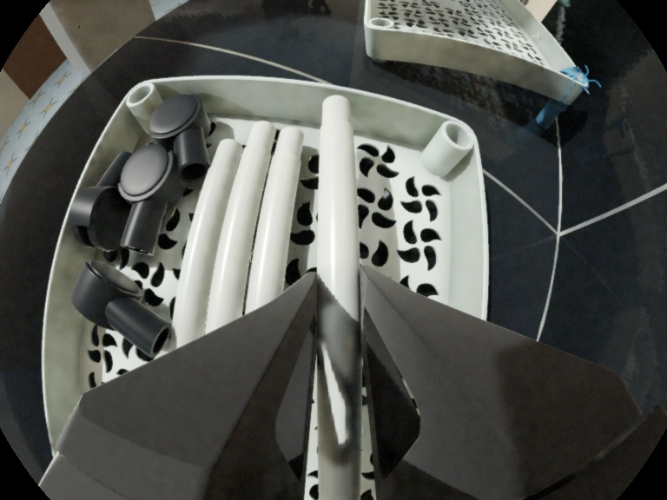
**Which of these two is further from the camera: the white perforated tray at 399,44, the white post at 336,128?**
The white perforated tray.

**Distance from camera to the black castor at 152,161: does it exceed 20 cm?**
No.

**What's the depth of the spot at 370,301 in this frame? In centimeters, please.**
6.3 cm.

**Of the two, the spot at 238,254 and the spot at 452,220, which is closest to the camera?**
The spot at 238,254.

